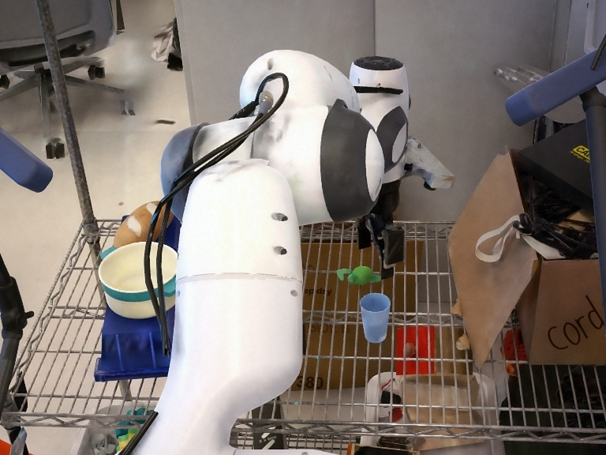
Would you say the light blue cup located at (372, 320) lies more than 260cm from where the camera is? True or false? False.
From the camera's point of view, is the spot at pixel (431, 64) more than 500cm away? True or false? False.
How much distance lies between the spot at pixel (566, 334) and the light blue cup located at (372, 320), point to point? Looks like 31cm.
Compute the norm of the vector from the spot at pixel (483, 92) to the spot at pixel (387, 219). Approximately 105cm.
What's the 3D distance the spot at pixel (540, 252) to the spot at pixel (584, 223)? Best guess: 10cm.
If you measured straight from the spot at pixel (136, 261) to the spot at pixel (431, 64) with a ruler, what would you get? Looks like 110cm.
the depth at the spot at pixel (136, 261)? Around 156cm.
